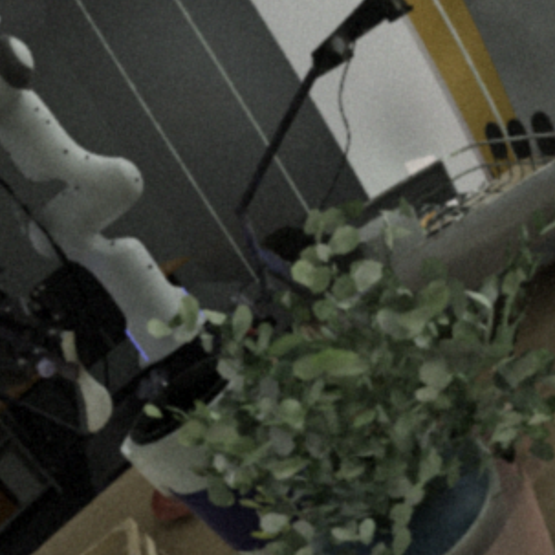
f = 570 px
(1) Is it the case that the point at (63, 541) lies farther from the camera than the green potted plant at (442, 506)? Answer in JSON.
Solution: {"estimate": true}
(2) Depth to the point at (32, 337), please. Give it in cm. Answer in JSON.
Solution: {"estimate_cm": 54.7}
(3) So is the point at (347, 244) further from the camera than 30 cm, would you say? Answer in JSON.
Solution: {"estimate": false}
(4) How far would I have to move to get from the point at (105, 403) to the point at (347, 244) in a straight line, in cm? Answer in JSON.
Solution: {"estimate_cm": 43.7}
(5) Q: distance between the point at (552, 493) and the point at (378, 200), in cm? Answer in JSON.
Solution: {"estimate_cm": 54.8}
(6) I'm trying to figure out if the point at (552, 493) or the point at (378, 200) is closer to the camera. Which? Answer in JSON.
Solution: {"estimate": "point at (552, 493)"}
